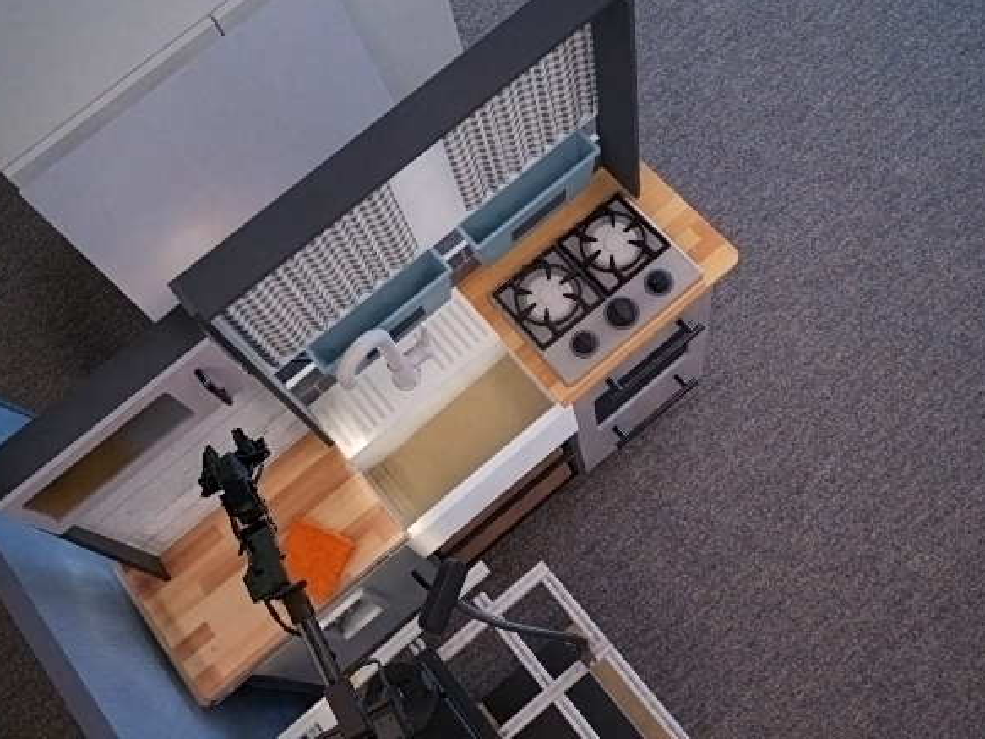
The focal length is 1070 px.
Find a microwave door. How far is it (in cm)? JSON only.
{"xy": [58, 486], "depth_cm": 132.8}
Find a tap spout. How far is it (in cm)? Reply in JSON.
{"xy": [347, 372], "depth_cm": 157.3}
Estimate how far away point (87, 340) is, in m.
2.519
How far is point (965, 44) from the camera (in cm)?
241.9
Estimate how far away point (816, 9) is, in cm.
251.4
